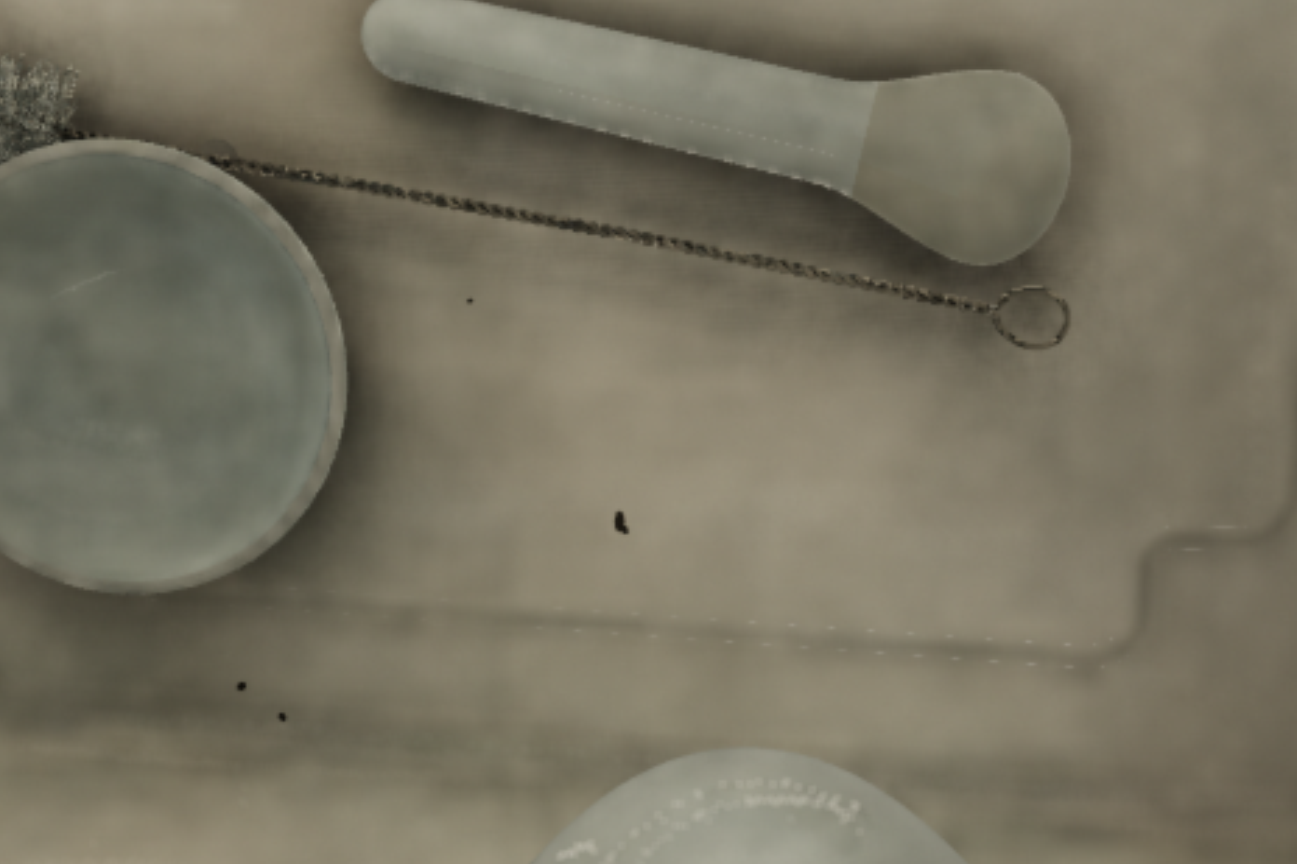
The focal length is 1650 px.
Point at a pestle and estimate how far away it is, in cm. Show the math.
Location: (1010, 135)
Edges: (427, 89), (1067, 179)
Span in pixels = sqrt((1067 - 427)^2 + (179 - 89)^2) = 646 px
Physical span: about 8.9 cm
Distance = focal length * physical span / span in pixels = 1650 * 8.9 / 646 = 22.7 cm
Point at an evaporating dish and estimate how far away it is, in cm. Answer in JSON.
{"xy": [183, 406], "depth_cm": 24.9}
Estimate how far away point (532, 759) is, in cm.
25.7
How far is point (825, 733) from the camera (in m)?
0.255
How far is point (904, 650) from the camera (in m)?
0.252
